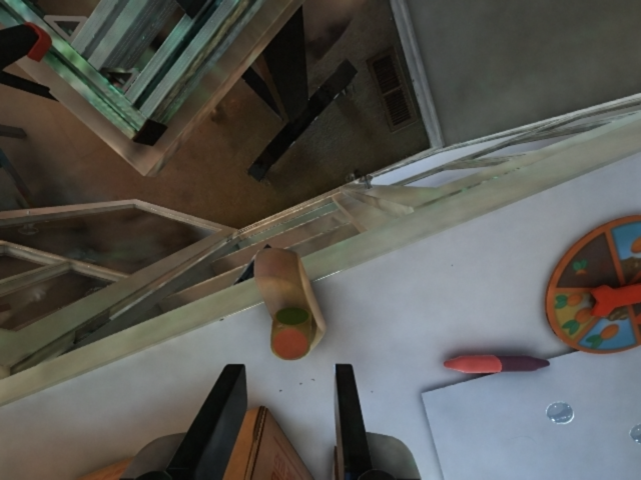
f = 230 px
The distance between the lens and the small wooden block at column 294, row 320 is 11.3 centimeters.
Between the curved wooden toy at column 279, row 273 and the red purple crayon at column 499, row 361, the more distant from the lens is the red purple crayon.
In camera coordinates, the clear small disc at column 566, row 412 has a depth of 16.6 centimeters.
